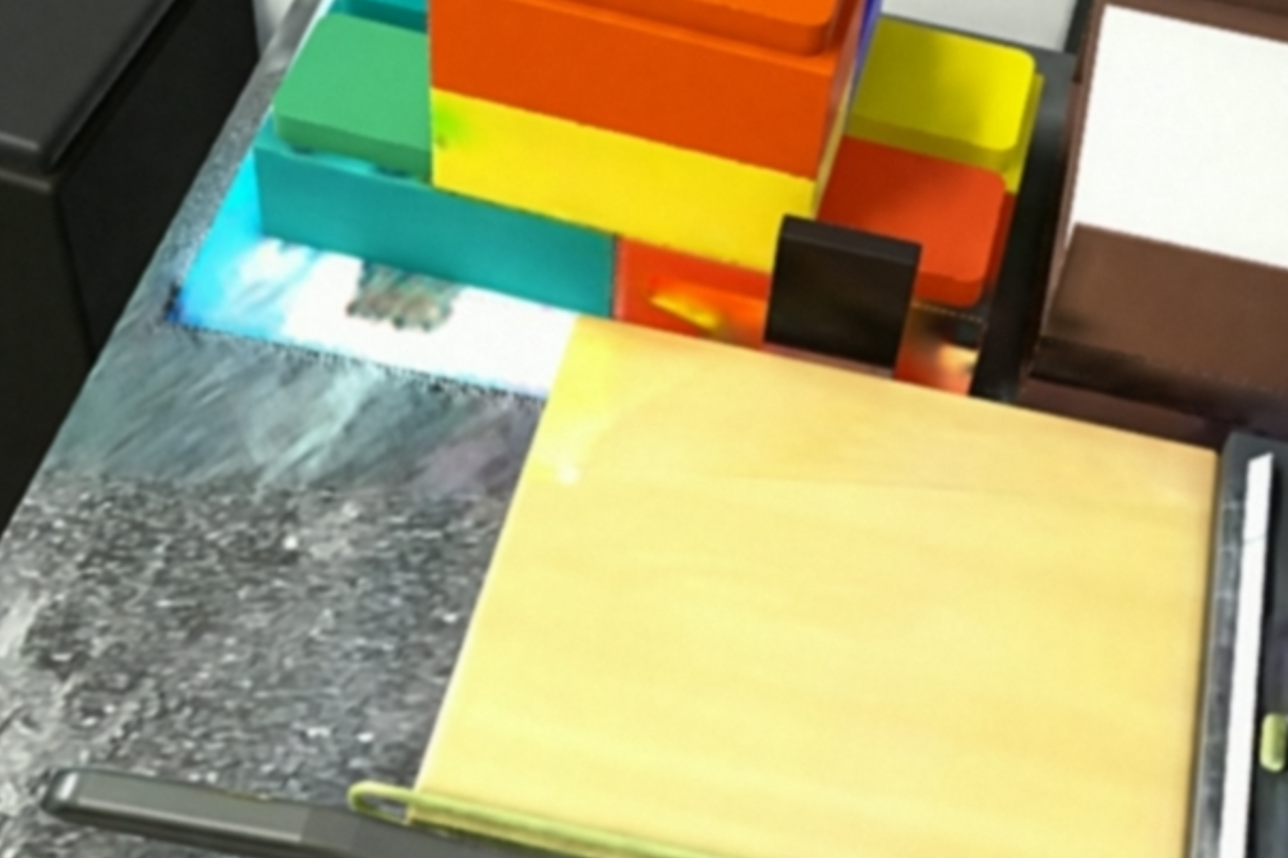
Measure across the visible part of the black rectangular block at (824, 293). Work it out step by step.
Actual span ≈ 6.6 cm
Opposite edges: (770, 282), (909, 312)
Apparent span = √((909 - 770)² + (312 - 282)²) = 142 px
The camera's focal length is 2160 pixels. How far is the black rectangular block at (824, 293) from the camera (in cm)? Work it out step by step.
Depth = focal length × actual span / apparent span = 2160 × 6.6 / 142 = 100.4 cm
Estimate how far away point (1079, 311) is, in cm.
100.4
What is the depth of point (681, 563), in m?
0.953
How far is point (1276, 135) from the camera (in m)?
1.110
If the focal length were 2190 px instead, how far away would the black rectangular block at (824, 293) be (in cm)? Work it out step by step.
Depth = focal length × actual span / apparent span = 2190 × 6.6 / 142 = 101.8 cm
